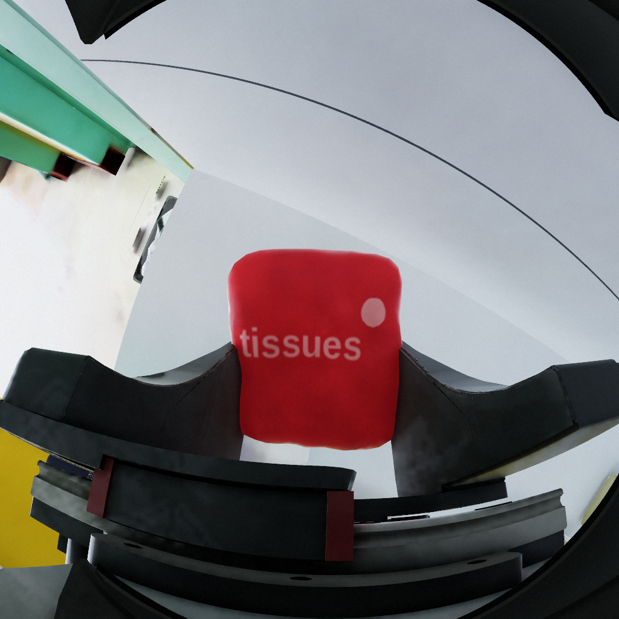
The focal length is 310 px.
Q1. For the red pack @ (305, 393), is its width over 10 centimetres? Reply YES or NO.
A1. NO

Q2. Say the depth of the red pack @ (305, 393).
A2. Estimated at 11.7 centimetres.

